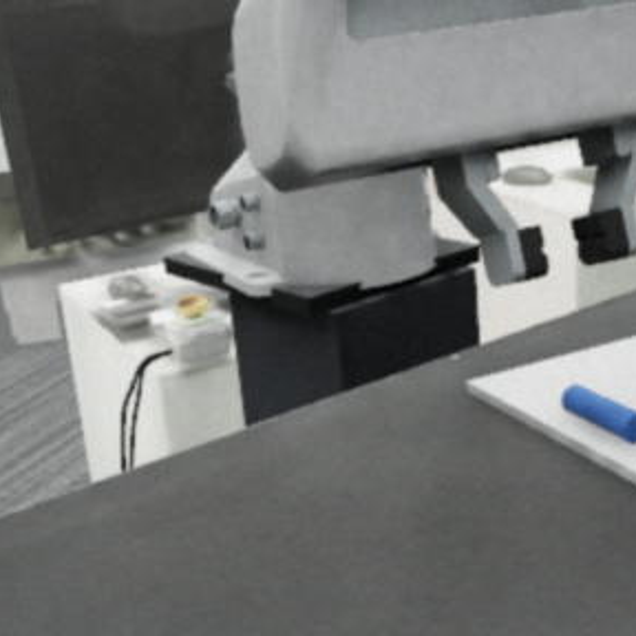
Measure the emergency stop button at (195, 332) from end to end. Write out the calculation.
Real size ≈ 8.3 cm
Endpoints: (189, 296), (200, 359)
Size in pixels = √((200 − 189)² + (359 − 296)²) = 64 px
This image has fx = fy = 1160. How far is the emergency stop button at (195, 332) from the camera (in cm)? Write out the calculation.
Distance = focal length × real size ÷ size in pixels = 1160 × 8.3 ÷ 64 = 150.4 cm
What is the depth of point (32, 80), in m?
1.501
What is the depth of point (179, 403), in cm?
147.2
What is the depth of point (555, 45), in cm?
38.7
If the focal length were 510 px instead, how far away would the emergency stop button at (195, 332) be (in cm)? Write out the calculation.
Distance = focal length × real size ÷ size in pixels = 510 × 8.3 ÷ 64 = 66.1 cm
